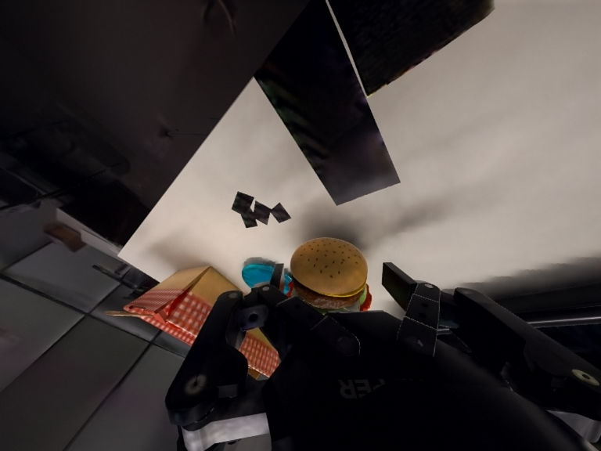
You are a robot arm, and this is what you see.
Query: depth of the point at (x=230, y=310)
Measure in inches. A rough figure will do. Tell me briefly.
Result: In this image, the depth of the point at (x=230, y=310) is roughly 3 in.
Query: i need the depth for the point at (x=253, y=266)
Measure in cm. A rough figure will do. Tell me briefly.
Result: The z-distance from the camera to the point at (x=253, y=266) is 26 cm.
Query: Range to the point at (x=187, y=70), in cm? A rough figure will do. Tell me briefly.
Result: Measured from the camera, the point at (x=187, y=70) is 83 cm away.
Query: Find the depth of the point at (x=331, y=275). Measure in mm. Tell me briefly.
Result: The point at (x=331, y=275) appears at a camera distance of 131 mm.
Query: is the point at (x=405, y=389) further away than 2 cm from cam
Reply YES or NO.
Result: YES
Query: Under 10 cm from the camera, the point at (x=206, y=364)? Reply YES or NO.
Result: YES
